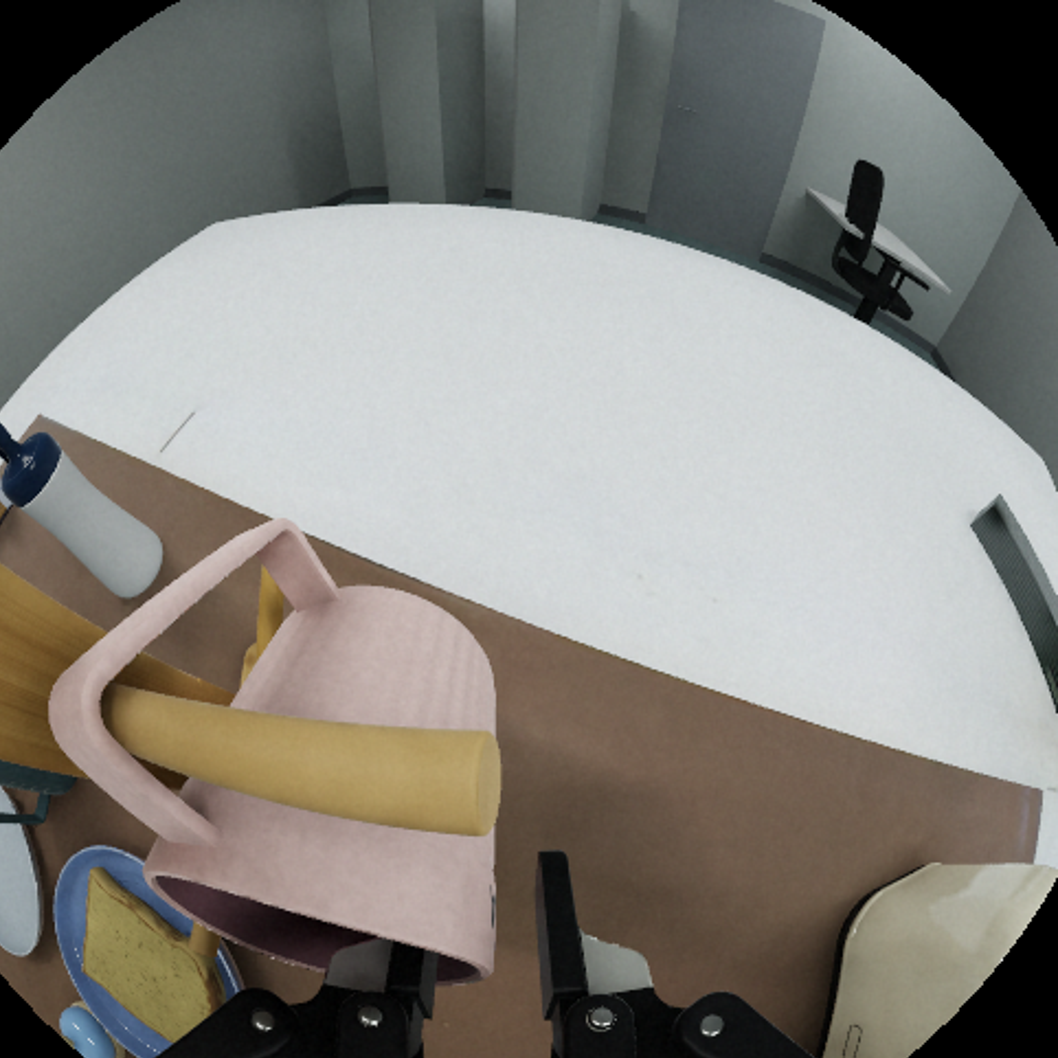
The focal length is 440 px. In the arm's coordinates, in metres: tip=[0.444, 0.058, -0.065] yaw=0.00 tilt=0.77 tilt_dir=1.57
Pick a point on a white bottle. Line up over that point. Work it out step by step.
White bottle: pixel (110, 543)
Where the gripper would land: (489, 867)
Offset right in the image ≈ -0.303 m
Offset up in the image ≈ 0.159 m
Image right, in the arm's axes = (cos(yaw), sin(yaw)) = (cos(0.00), sin(0.00)) = (1.000, 0.000)
Image up, in the arm's axes = (-sin(yaw), cos(yaw)) = (0.000, 1.000)
Move = offset right × image right + offset up × image up = -0.303 × (1.000, 0.000) + 0.159 × (0.000, 1.000) = (-0.303, 0.159) m
Goal = tip + move = (0.444, 0.058) + (-0.303, 0.159) = (0.141, 0.217) m
Distance to move = √((-0.303)² + 0.159²) = 0.342 m
Lined up before the move (within 0.02 m)? 0.342 ≥ 0.02, so no
